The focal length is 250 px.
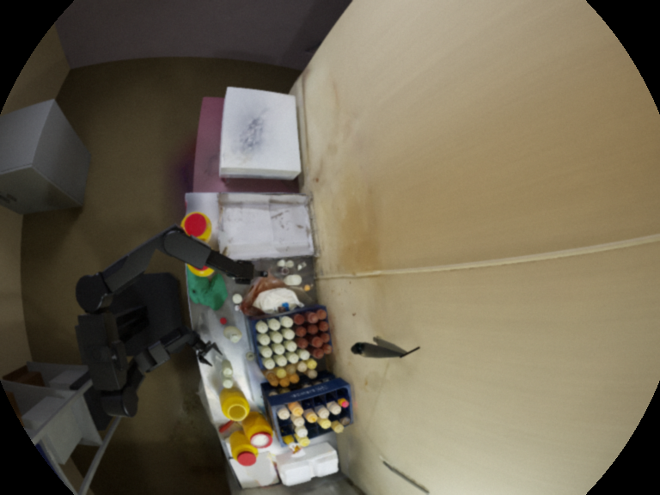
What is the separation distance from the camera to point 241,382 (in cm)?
120.6

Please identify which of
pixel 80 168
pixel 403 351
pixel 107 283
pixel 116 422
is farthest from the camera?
pixel 80 168

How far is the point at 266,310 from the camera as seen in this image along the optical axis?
1.267 meters

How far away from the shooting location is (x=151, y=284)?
1438 mm

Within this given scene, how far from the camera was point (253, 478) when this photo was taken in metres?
1.078

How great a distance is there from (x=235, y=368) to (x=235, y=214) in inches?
34.85

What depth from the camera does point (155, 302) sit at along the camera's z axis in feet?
4.694

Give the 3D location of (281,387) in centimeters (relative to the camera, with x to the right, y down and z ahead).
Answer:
(-27.4, 78.7, 121.0)

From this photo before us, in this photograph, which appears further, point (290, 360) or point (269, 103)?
point (269, 103)

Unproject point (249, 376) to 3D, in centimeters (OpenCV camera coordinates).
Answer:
(-46.7, 75.2, 123.7)

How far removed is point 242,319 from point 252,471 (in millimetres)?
1105

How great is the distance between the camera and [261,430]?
1.009m

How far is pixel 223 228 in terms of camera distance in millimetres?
1283

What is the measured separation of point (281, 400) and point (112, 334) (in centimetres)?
85.2

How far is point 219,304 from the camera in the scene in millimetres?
1215

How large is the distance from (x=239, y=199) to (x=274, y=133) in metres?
0.519

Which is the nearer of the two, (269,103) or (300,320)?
(300,320)
